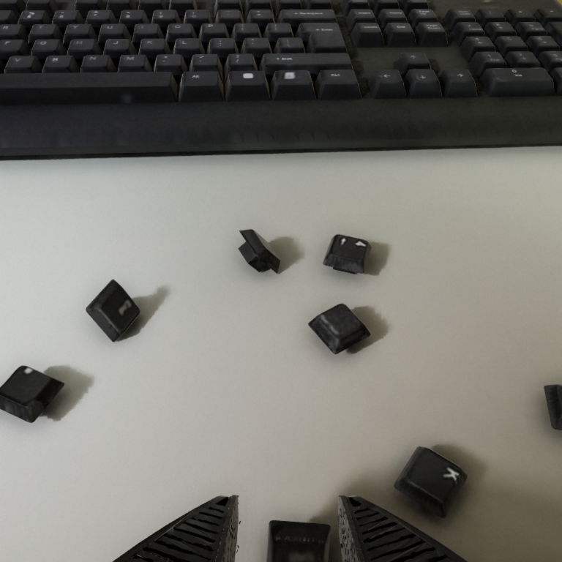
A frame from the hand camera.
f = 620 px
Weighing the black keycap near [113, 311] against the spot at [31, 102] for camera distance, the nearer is the black keycap near [113, 311].
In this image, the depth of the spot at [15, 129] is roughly 30.1 centimeters.
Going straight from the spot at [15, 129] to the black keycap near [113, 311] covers 12.5 centimeters.
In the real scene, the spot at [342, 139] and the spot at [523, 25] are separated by 15.2 centimeters, point to point.
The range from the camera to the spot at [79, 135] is 30.3 centimeters.
